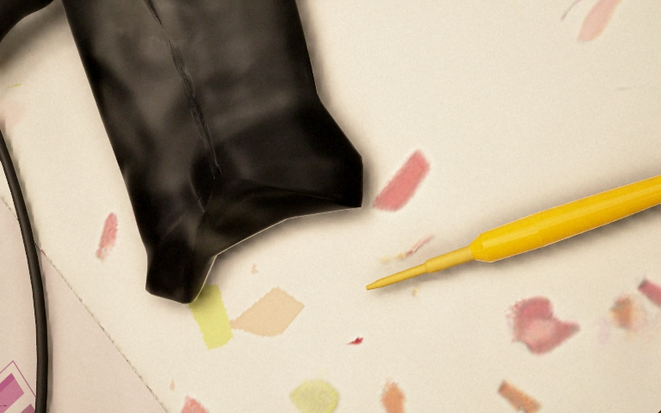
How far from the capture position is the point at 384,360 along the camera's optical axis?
286 millimetres

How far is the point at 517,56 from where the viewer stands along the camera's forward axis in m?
0.282

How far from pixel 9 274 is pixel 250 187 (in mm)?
131

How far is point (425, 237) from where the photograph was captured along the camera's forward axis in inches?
11.25

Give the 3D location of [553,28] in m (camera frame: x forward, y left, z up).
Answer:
(0.279, -0.082, 0.065)

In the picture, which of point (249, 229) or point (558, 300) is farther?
point (249, 229)

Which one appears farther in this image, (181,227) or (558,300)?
(181,227)

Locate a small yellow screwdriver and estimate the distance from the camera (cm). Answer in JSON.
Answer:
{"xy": [594, 211], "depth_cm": 25.7}

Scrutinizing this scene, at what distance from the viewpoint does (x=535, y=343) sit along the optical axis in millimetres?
270

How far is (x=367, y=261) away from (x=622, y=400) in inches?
4.00

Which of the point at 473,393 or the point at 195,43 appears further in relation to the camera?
the point at 195,43

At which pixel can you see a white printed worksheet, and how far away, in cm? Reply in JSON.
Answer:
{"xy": [73, 359], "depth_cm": 32.4}

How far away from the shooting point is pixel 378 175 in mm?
294

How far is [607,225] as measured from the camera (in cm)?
26.7

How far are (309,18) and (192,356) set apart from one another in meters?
0.145

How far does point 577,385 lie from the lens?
0.265 metres

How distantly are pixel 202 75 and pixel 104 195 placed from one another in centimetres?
7.4

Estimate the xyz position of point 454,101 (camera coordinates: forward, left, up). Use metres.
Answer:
(0.288, -0.047, 0.040)

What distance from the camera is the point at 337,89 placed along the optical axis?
302 mm
